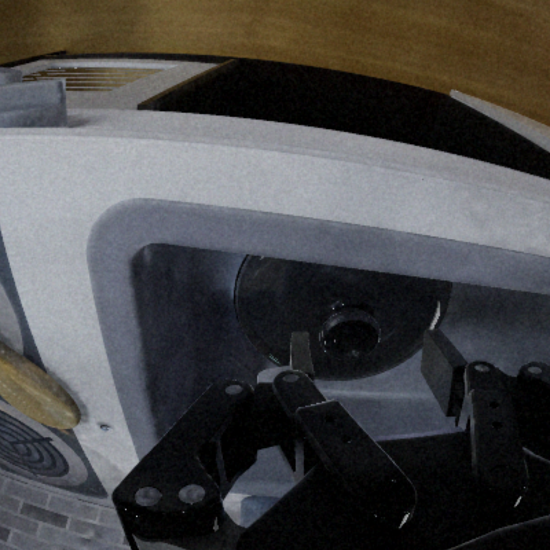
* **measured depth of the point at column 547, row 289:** 0.12 m
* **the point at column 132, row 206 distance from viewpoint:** 0.11 m
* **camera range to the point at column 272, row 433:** 0.12 m
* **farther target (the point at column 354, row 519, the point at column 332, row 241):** the point at column 332, row 241
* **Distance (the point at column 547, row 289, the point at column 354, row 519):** 0.11 m
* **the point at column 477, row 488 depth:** 0.06 m
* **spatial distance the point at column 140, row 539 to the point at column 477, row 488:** 0.07 m
